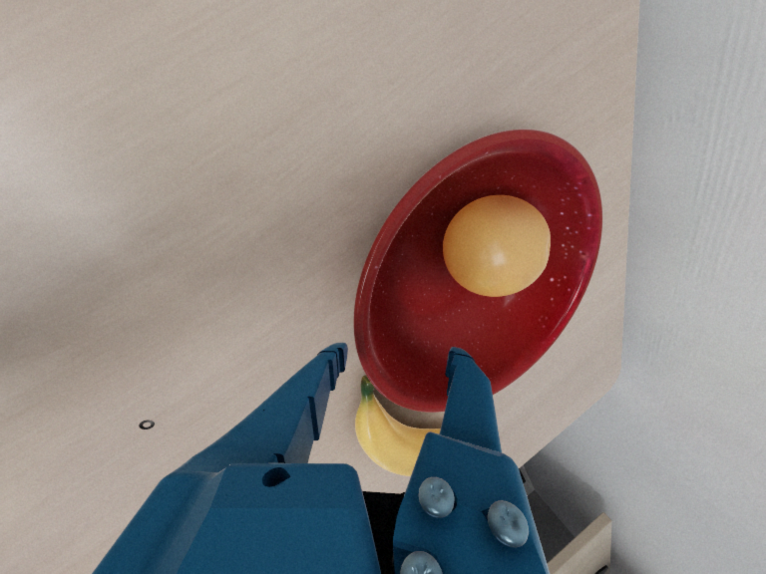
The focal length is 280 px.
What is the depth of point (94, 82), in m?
0.10
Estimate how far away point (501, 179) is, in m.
0.17
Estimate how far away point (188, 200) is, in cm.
12.8
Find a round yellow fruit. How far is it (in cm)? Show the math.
Position in the image: (481, 259)
Edge pixels: (496, 195), (496, 296)
Size in pixels = 296 - 195 = 101 px
Physical size: about 5.6 cm
Depth = focal length * physical size / size in pixels = 280 * 5.6 / 101 = 15.5 cm
